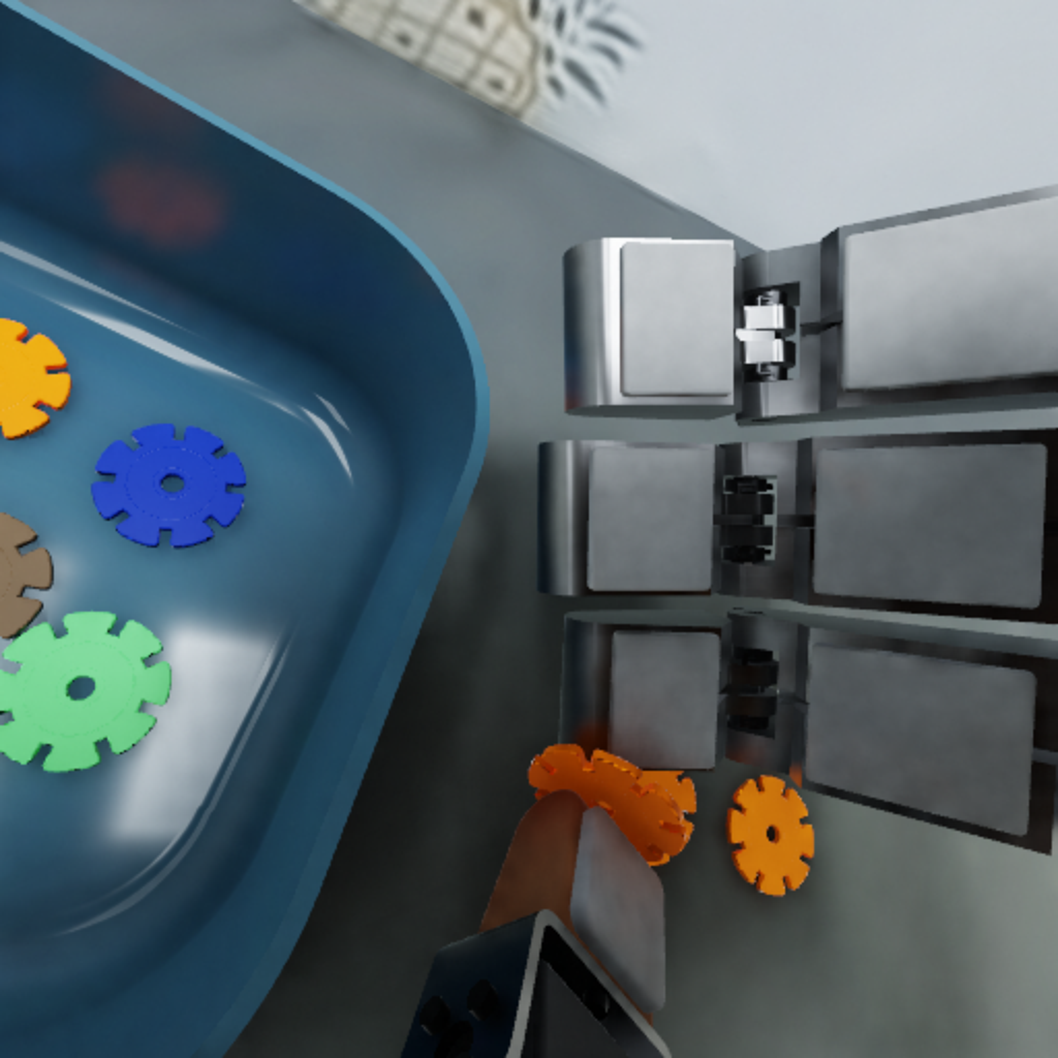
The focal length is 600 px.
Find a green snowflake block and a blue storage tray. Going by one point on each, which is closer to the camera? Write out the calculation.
Green snowflake block: pixel (52, 726), depth: about 12.1 cm
Blue storage tray: pixel (279, 620), depth: about 14.6 cm
Depths: 12.1 < 14.6
Answer: green snowflake block
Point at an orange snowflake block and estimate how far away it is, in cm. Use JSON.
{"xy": [27, 360], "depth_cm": 14.0}
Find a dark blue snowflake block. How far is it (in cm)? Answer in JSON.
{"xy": [153, 519], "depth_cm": 14.0}
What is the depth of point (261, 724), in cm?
13.7
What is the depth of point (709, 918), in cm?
16.7
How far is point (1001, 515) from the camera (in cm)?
9.6
